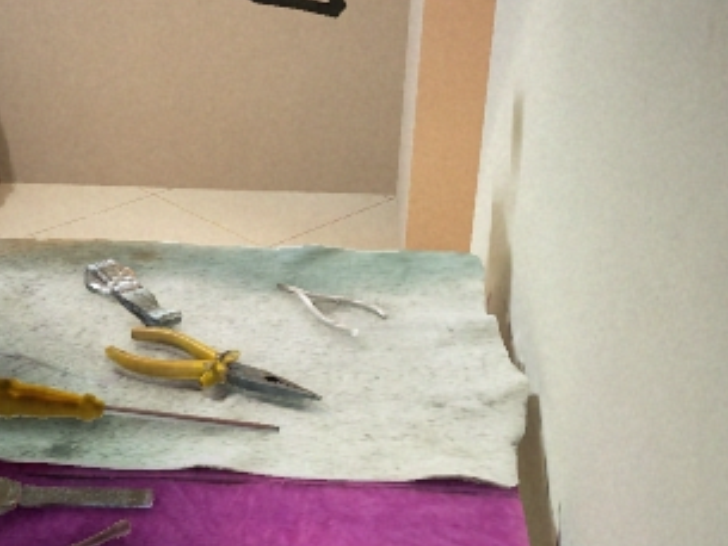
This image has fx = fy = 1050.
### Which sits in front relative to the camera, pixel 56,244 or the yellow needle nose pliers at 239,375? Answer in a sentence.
Checking pixel 56,244 against the yellow needle nose pliers at 239,375, the one with less depth is the yellow needle nose pliers at 239,375.

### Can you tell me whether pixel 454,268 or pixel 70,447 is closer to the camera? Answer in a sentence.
In the depth comparison of pixel 454,268 and pixel 70,447, the closer one is pixel 70,447.

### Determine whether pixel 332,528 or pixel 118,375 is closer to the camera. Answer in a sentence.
Of pixel 332,528 and pixel 118,375, the lower depth value goes to pixel 332,528.

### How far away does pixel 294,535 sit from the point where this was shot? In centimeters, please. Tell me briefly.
The camera sees pixel 294,535 at a depth of 59.1 cm.

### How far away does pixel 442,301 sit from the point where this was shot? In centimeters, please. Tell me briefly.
The depth of pixel 442,301 is 84.6 cm.

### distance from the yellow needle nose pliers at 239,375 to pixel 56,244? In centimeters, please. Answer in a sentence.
The segment joining the yellow needle nose pliers at 239,375 and pixel 56,244 has a length of 29.3 cm.

